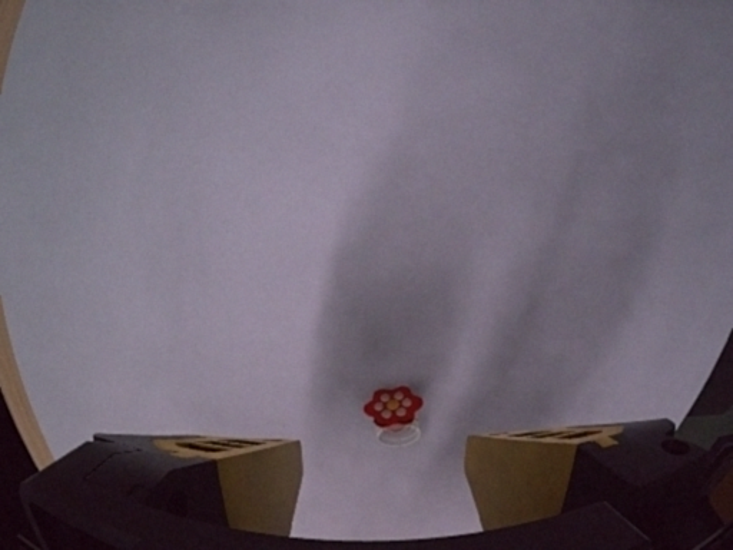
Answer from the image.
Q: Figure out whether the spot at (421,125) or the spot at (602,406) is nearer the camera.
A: the spot at (421,125)
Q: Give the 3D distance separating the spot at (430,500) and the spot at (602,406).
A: about 0.113 metres
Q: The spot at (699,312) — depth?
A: about 0.131 metres
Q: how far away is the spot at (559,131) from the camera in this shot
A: about 0.106 metres
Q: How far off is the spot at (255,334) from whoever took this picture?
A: about 0.131 metres
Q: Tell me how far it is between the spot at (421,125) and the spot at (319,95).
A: about 0.036 metres
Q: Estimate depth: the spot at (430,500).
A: about 0.167 metres
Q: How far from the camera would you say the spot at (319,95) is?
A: about 0.103 metres
